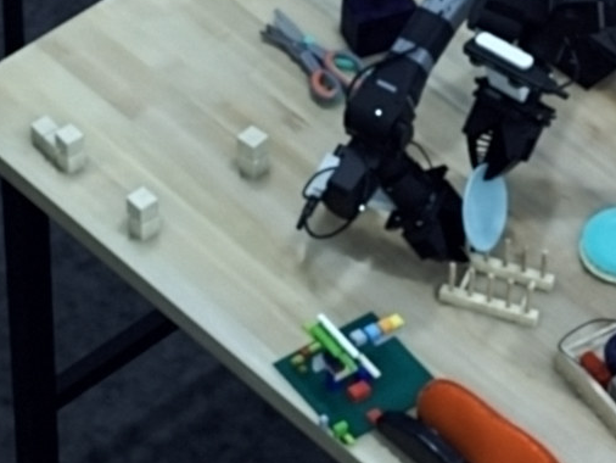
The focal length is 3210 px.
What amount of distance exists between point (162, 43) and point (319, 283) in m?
0.50

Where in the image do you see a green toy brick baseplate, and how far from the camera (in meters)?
[339, 372], 4.082 meters

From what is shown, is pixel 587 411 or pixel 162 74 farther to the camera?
pixel 162 74

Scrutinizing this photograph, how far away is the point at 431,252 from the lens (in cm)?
421.6

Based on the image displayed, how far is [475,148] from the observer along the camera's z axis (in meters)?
4.17

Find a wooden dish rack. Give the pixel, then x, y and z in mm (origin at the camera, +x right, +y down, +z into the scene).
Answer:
(451, 294), at (188, 82, 4215)

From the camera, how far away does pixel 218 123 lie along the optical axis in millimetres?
4438

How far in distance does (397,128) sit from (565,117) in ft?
1.48

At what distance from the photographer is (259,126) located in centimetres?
443.7

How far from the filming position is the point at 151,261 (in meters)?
4.26

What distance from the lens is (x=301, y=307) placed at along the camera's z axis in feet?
13.82

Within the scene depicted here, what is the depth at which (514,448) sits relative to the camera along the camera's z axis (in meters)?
3.95

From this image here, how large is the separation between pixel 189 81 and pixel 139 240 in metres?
0.31

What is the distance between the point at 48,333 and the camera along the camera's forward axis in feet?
15.76

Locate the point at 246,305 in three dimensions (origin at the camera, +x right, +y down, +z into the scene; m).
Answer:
(-0.081, 0.097, 4.214)

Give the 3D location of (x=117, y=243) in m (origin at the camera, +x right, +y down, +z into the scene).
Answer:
(-0.255, 0.016, 4.281)

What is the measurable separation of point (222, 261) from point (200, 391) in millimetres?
975
